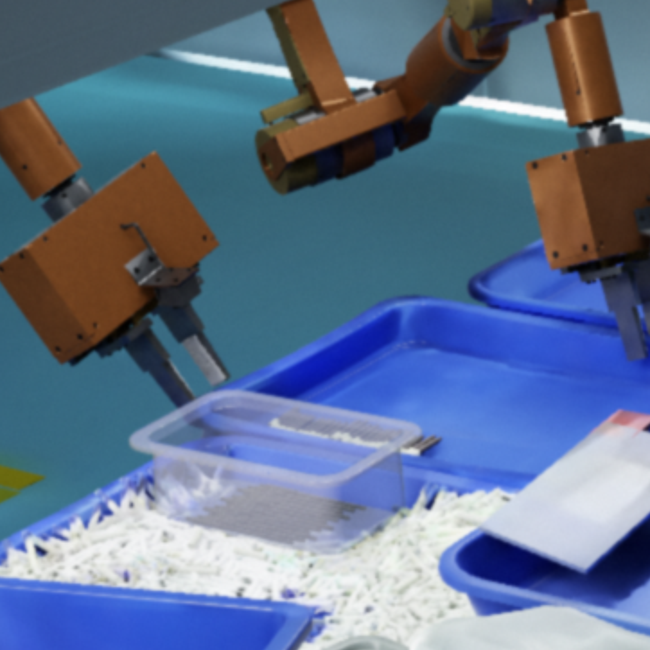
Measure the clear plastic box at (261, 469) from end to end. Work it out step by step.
True span ≈ 19.0 cm
Endpoints: (129, 444), (403, 496)
Span in the image = √((403 − 129)² + (496 − 444)²) = 279 px
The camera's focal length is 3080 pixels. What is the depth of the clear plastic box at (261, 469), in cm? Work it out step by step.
Depth = focal length × true span / span in the image = 3080 × 19.0 / 279 = 209.7 cm
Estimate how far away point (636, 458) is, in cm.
191.3
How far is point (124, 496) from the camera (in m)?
2.116
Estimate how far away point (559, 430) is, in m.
2.285
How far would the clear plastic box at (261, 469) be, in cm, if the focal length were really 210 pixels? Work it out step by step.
Depth = focal length × true span / span in the image = 210 × 19.0 / 279 = 14.3 cm
